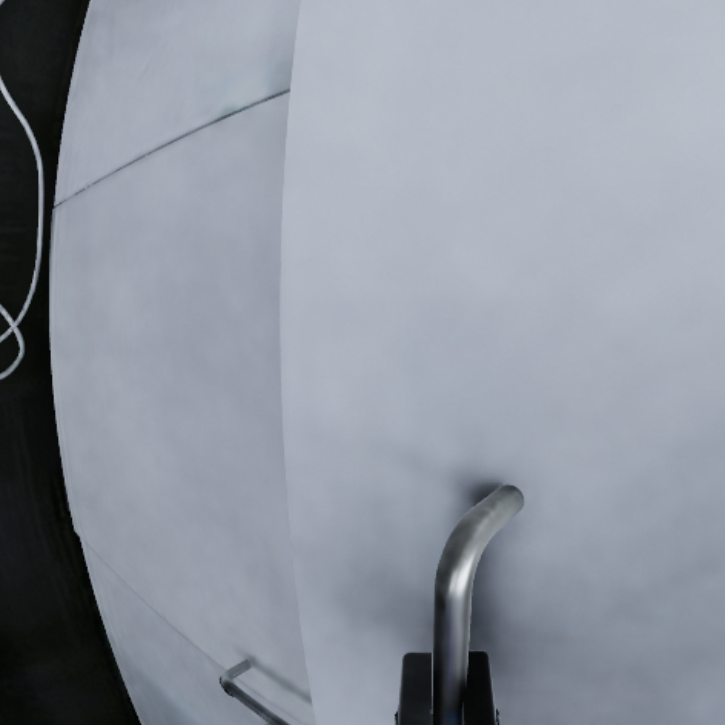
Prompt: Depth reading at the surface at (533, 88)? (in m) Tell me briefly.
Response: Its depth is about 0.095 m.

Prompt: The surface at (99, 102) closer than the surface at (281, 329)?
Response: nope

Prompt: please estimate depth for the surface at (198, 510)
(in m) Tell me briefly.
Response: Its depth is about 0.342 m.

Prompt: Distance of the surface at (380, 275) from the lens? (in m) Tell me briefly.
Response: Approximately 0.128 m.

